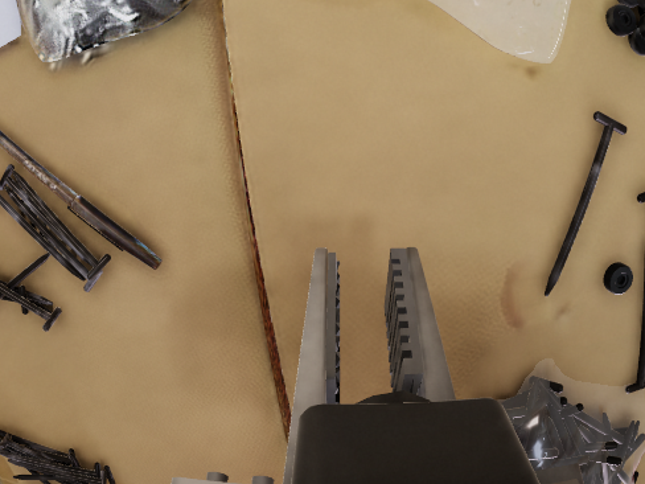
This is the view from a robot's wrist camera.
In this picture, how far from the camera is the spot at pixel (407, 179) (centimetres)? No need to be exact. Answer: The spot at pixel (407, 179) appears at a camera distance of 19 centimeters.
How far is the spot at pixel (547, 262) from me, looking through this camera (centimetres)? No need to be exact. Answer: The z-distance from the camera to the spot at pixel (547, 262) is 19 centimeters.
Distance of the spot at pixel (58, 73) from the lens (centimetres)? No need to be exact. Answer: In this image, the depth of the spot at pixel (58, 73) is roughly 23 centimeters.
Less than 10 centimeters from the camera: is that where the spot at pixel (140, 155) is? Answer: no
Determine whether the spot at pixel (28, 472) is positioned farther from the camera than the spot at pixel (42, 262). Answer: yes
